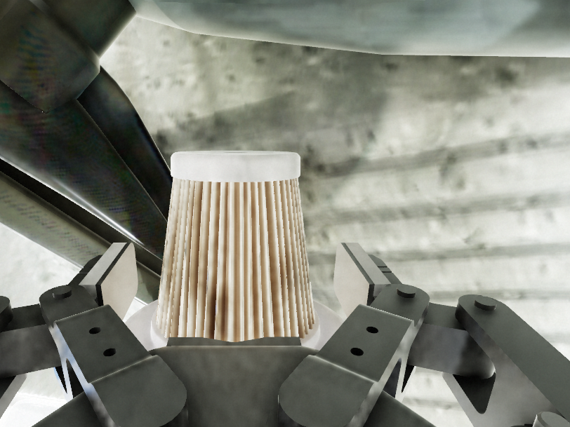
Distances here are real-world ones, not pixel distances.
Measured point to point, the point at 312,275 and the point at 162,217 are 8.3 cm apart.
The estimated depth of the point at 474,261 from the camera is 17.9 cm.
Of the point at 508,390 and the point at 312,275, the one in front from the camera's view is the point at 508,390.
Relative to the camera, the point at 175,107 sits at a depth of 18.7 cm.
